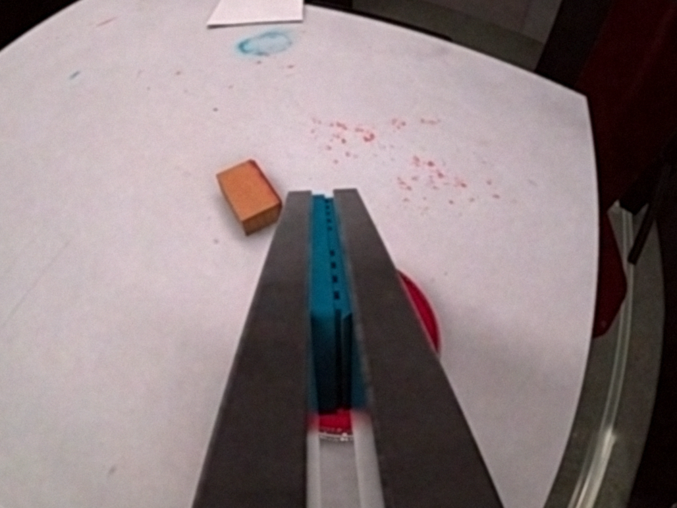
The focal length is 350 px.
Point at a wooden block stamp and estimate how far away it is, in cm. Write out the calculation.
Pixel: (240, 184)
Edges: (229, 206), (271, 184)
Size in the image = sqrt((271 - 229)**2 + (206 - 184)**2) = 47 px
Real size ~ 2.4 cm
Distance = focal length * real size / size in the image = 350 * 2.4 / 47 = 17.9 cm
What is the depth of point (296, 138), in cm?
21.6
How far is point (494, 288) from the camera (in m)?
0.154
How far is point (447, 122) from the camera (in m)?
0.230
